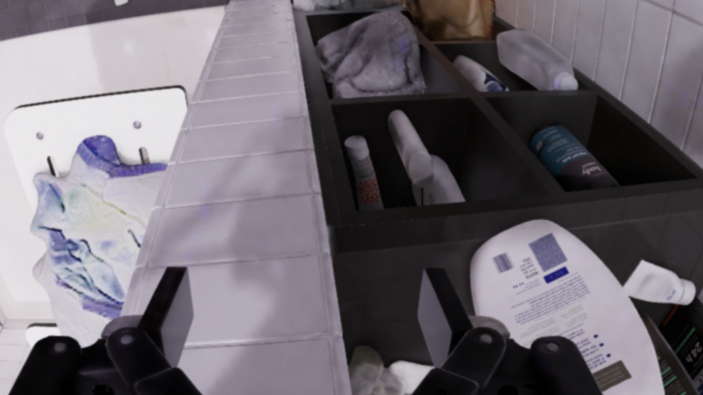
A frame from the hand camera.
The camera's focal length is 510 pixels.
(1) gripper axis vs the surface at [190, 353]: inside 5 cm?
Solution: No
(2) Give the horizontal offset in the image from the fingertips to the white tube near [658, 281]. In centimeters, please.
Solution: Right: 36.4 cm
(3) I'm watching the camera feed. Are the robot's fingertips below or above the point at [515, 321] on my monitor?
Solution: Above
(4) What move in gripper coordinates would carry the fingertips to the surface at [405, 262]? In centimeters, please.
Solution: Right: 8.2 cm, then down: 10.6 cm, then forward: 19.1 cm
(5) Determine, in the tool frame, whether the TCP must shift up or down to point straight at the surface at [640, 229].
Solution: Down
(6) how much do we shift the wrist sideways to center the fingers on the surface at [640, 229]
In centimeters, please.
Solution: Right: 31.5 cm
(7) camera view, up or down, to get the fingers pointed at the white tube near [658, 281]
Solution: Down
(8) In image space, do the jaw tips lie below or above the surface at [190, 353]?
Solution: Above
